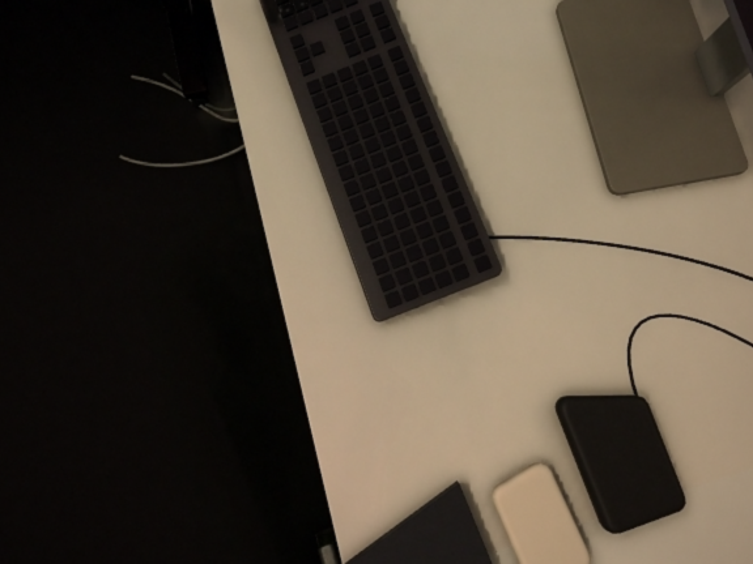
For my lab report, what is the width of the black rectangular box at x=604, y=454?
0.087 metres

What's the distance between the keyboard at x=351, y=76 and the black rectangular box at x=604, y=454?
About 0.487 metres.

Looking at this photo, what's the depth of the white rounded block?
0.485 metres from the camera.

